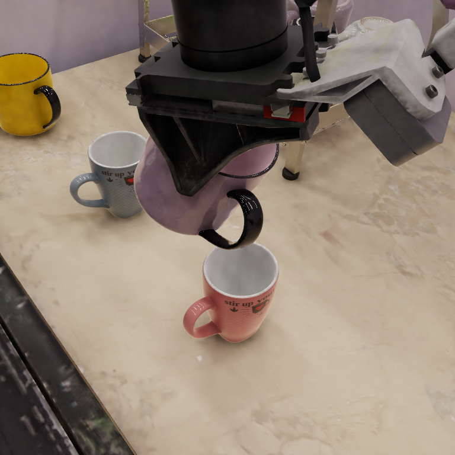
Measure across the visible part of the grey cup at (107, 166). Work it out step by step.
Real size ≈ 9.0 cm
Opposite edges: (106, 208), (109, 132)
Size in the image = √((109 - 106)² + (208 - 132)²) = 76 px
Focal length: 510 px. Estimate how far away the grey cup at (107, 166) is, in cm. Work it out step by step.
Distance = focal length · real size / size in the image = 510 · 9.0 / 76 = 60.4 cm
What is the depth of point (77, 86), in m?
0.842
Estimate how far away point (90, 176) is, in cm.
57.3
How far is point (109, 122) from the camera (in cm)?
77.2
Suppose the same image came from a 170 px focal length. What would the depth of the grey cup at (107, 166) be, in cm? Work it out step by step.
Distance = focal length · real size / size in the image = 170 · 9.0 / 76 = 20.1 cm
